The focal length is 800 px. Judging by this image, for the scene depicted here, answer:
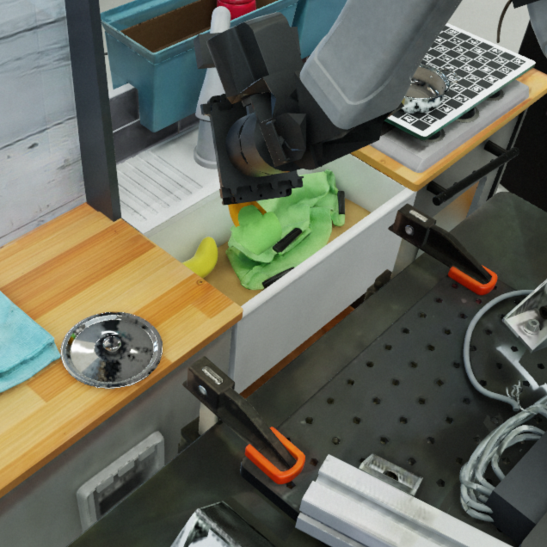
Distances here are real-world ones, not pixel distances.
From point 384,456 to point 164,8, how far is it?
2.146 feet

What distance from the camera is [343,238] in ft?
3.205

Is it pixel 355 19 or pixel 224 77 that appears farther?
pixel 224 77

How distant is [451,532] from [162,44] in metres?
0.733

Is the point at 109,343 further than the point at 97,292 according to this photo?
No

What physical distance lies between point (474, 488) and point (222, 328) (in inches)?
14.58

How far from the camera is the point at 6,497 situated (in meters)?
0.725

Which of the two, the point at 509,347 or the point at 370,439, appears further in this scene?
the point at 509,347

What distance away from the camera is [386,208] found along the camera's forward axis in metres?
1.026

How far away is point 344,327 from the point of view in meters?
0.675

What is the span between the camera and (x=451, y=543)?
495 millimetres

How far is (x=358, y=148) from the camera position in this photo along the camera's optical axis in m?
0.625

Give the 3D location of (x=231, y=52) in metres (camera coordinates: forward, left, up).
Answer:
(0.645, 0.032, 0.174)

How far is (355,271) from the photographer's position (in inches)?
41.21

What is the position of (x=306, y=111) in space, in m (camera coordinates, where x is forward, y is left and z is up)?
(0.586, -0.024, 0.117)

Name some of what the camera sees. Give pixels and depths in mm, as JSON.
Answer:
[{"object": "orange toy vegetable", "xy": [247, 223], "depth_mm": 799}]

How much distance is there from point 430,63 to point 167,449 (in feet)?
2.218

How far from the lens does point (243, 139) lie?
0.685 metres
